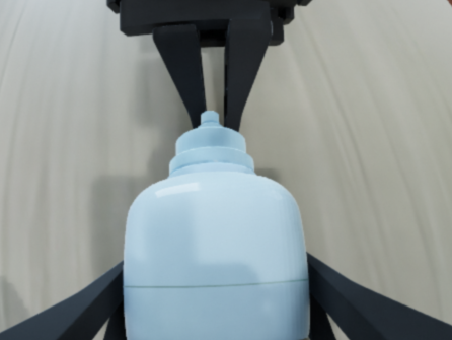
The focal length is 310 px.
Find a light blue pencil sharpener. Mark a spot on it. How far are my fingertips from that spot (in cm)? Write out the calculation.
Where the fingertips would meet: at (216, 269), depth ≈ 11.4 cm
Light blue pencil sharpener: at (192, 317), depth ≈ 7.8 cm
Forward = object depth − fingertip depth = 7.8 − 11.4 = -3.6 cm
Right of the fingertips ≈ -0.7 cm
Down from the fingertips ≈ 0.3 cm
Distance = √(forward² + right² + down²) = √((-3.6)² + (-0.7)² + 0.3²) = 3.7 cm
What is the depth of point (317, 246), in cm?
17.0
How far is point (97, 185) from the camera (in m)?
0.186
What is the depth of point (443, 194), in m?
0.178
